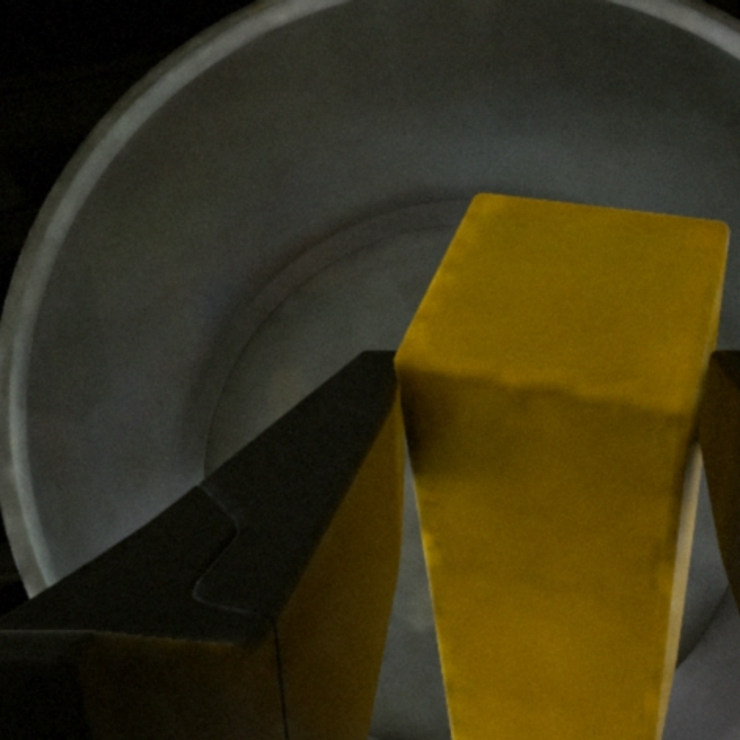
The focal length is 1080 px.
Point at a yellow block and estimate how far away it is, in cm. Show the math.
Pixel: (589, 523)
Edge pixels: (410, 465), (697, 500)
Span in the image = sqrt((697 - 410)^2 + (500 - 465)^2) = 289 px
Physical span: about 3.1 cm
Distance from the camera = focal length * physical span / span in the image = 1080 * 3.1 / 289 = 11.6 cm
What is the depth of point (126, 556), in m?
0.07
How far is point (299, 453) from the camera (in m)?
0.08
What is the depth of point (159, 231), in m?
0.25
